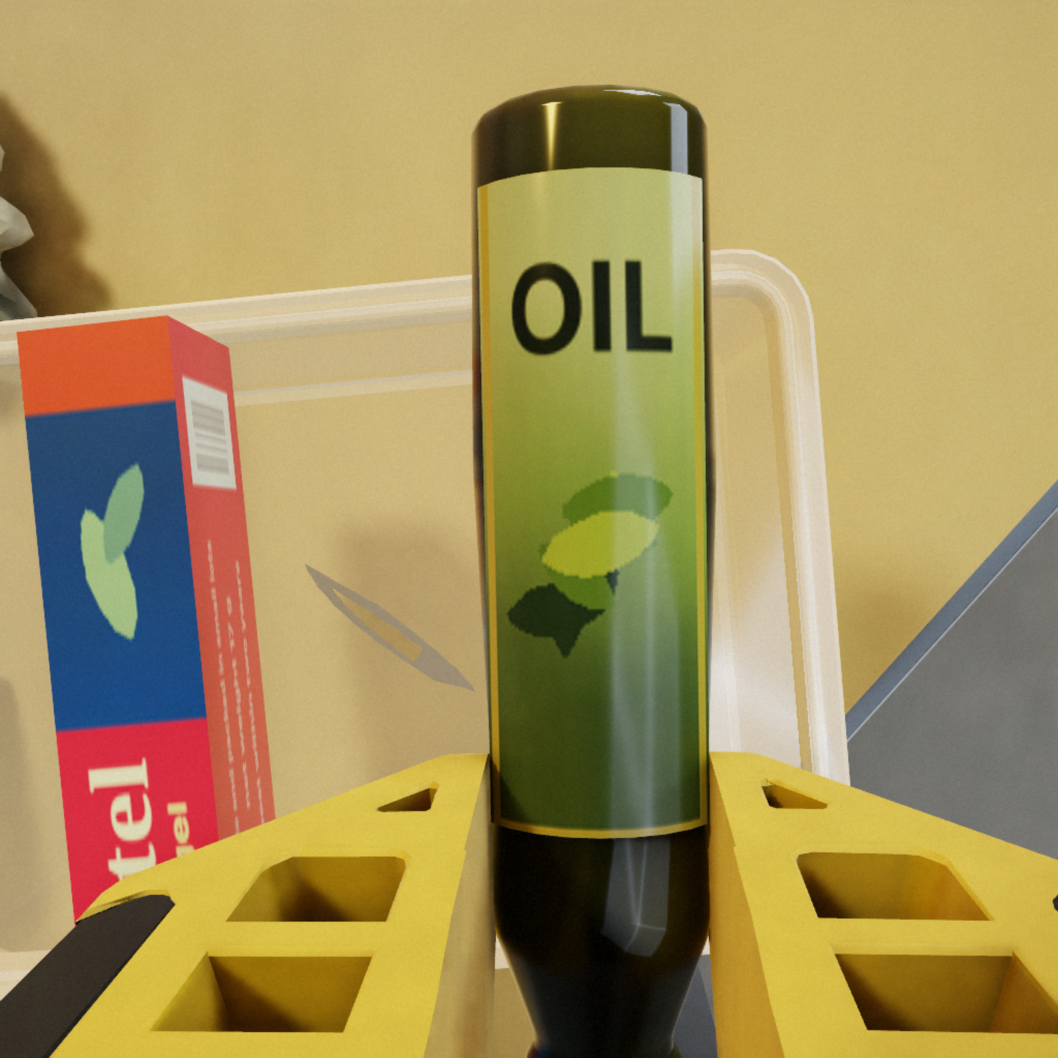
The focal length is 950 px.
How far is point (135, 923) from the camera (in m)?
0.06
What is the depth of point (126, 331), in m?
0.12
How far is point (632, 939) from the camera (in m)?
0.09
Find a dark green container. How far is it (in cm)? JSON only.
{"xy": [547, 164], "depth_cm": 8.4}
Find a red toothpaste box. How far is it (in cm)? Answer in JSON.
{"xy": [150, 454], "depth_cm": 11.9}
